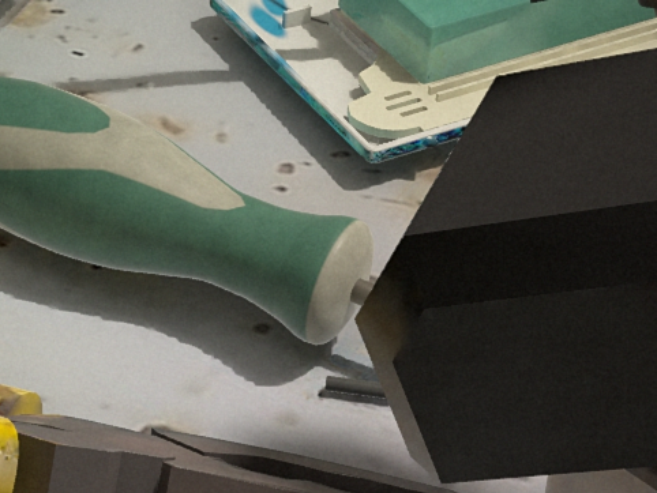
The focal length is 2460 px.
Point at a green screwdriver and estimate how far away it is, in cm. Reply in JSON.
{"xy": [21, 131], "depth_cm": 48.1}
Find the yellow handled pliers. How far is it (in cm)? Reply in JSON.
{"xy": [33, 463], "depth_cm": 41.1}
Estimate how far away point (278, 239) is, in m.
0.470
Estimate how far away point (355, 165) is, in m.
0.531
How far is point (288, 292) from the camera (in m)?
0.467
